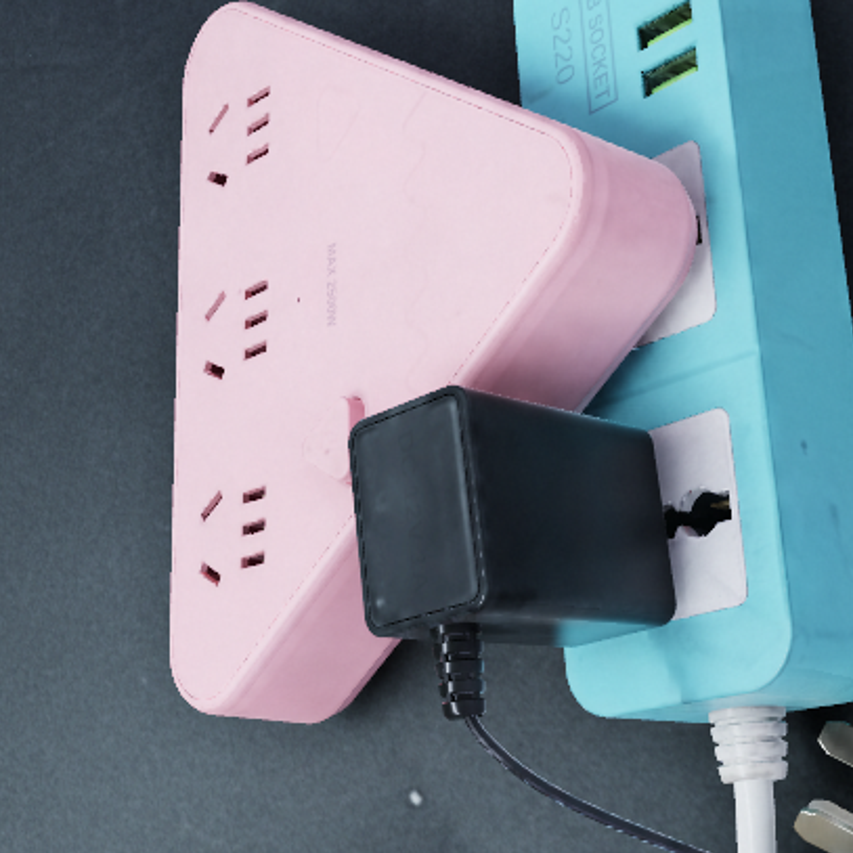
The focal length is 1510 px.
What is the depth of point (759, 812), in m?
0.261
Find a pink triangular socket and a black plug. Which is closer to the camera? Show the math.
Pink triangular socket: at (365, 250), depth ~ 27.6 cm
Black plug: at (556, 518), depth ~ 23.5 cm
Compare the depths: 23.5 < 27.6
Closer to the camera: black plug
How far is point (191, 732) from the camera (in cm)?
33.0
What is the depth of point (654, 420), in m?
0.264
